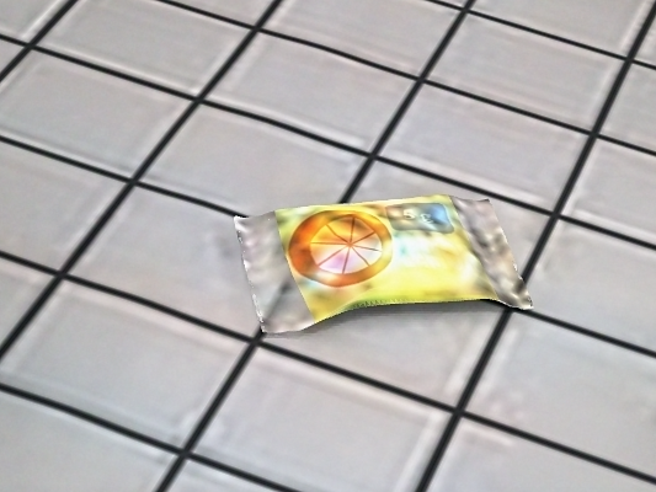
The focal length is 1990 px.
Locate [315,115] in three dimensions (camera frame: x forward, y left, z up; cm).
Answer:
(50.6, 0.3, 3.3)

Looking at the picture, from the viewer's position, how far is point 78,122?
49.3cm

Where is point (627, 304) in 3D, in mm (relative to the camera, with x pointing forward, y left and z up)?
(464, -70, -14)

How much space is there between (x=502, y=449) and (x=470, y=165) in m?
0.099

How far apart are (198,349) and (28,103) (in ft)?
0.317

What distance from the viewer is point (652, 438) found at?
431 millimetres

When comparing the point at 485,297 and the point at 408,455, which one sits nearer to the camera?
the point at 408,455

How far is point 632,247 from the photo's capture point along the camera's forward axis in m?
0.481

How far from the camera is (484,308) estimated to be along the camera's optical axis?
457mm

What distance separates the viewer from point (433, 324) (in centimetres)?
45.1

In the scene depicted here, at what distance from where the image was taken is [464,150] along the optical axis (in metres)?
0.503

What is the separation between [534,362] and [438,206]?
5.0 centimetres

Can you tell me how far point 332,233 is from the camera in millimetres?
461

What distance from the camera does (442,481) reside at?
413 mm

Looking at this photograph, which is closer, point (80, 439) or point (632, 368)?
point (80, 439)

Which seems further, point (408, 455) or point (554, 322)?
point (554, 322)

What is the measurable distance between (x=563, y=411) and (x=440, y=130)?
102 mm
